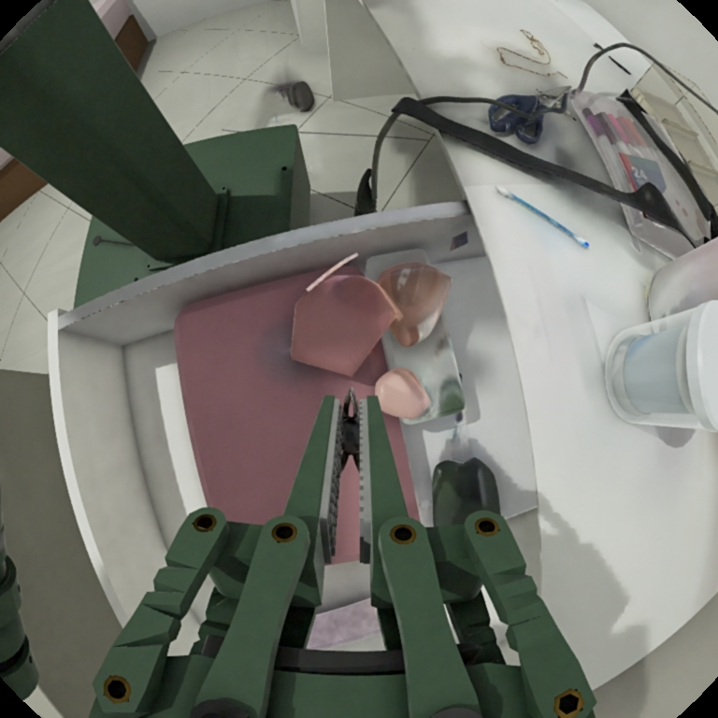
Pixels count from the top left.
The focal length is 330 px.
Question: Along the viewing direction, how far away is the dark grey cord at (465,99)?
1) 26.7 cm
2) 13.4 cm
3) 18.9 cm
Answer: 3) 18.9 cm

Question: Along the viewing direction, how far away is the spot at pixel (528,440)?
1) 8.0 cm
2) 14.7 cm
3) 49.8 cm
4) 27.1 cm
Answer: 4) 27.1 cm

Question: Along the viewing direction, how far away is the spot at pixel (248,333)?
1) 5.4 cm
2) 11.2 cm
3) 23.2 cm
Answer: 3) 23.2 cm

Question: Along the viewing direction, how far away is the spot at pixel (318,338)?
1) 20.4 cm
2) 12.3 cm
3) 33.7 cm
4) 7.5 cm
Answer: 1) 20.4 cm

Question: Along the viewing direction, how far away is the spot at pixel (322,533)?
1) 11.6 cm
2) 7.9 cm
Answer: 2) 7.9 cm

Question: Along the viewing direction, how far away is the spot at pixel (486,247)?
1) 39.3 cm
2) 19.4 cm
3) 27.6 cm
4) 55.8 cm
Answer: 2) 19.4 cm

